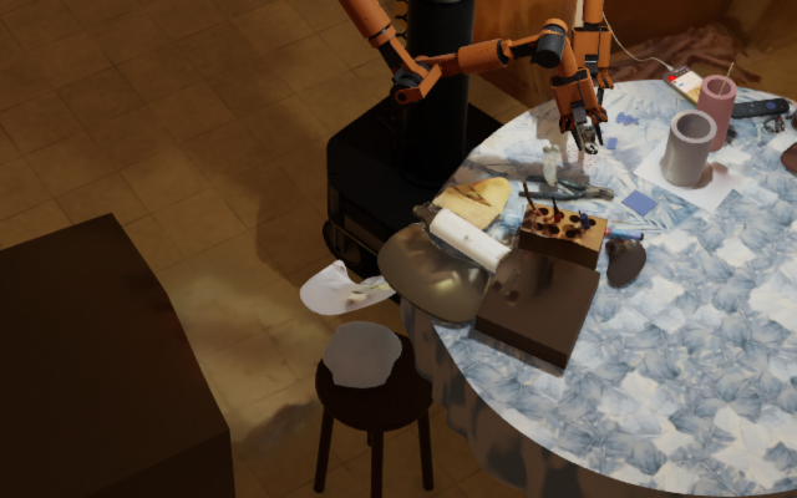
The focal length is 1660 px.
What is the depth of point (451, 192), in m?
3.67
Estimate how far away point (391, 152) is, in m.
4.27
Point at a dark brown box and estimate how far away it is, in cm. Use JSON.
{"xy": [538, 314], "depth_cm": 342.3}
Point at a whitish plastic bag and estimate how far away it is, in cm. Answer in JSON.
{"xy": [367, 362], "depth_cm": 366.9}
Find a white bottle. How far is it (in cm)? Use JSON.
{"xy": [461, 232], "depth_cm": 356.8}
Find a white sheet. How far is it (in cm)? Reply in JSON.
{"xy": [709, 183], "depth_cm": 375.0}
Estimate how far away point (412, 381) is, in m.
3.74
